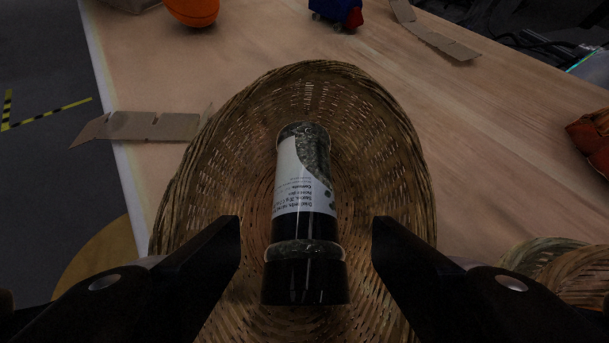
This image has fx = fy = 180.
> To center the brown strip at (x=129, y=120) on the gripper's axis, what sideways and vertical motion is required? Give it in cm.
19.8 centimetres left, then 7.3 centimetres up
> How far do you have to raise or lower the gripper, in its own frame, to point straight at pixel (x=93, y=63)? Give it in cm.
16.9 centimetres up
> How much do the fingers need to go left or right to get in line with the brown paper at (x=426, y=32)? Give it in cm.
22.3 centimetres right
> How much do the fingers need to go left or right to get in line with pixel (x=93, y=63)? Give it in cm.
31.5 centimetres left
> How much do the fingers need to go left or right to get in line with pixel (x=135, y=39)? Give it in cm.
28.4 centimetres left
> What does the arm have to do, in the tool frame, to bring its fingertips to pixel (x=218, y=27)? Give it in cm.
15.8 centimetres left, then 26.4 centimetres up, then 28.1 centimetres forward
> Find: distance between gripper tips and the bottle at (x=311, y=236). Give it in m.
about 0.019 metres
